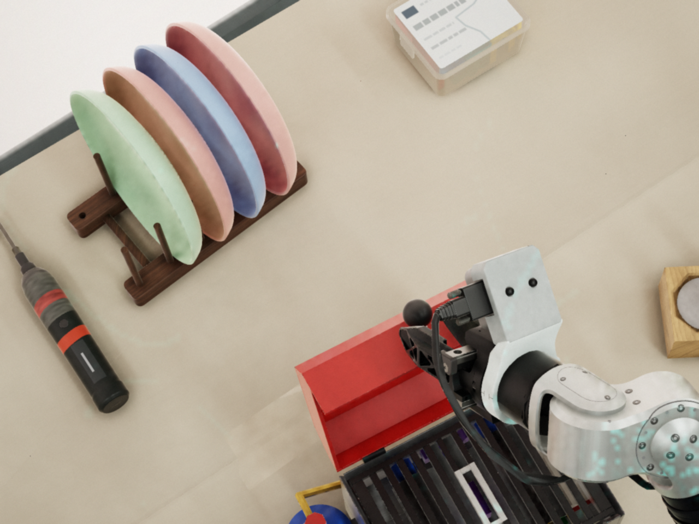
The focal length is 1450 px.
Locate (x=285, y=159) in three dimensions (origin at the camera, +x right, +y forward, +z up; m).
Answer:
(-0.056, 1.267, 0.089)

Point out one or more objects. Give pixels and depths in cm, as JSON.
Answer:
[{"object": "grate", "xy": [411, 512], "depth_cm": 116.4}, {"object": "tool block", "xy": [683, 339], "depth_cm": 127.6}, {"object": "green plate", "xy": [110, 128], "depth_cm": 134.1}]

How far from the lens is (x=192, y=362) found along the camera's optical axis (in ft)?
4.38

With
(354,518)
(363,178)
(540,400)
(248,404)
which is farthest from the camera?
(363,178)

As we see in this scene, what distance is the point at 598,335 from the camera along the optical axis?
4.354 ft

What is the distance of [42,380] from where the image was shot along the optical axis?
4.383 ft

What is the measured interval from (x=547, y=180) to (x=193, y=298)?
1.171 feet

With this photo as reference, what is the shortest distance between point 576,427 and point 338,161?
1.943 ft

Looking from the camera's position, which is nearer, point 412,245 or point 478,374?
point 478,374

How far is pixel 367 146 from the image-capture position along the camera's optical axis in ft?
4.67

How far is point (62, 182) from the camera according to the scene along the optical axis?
1.42 meters

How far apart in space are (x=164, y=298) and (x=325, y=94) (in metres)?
0.27

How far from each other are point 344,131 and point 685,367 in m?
0.40

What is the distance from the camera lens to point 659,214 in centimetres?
137.5

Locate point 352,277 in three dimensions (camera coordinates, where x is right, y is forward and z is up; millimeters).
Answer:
(3, 1364, -14)

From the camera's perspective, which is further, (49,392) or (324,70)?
(324,70)

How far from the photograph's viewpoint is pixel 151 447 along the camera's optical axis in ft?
4.28

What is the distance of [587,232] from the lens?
1371 millimetres
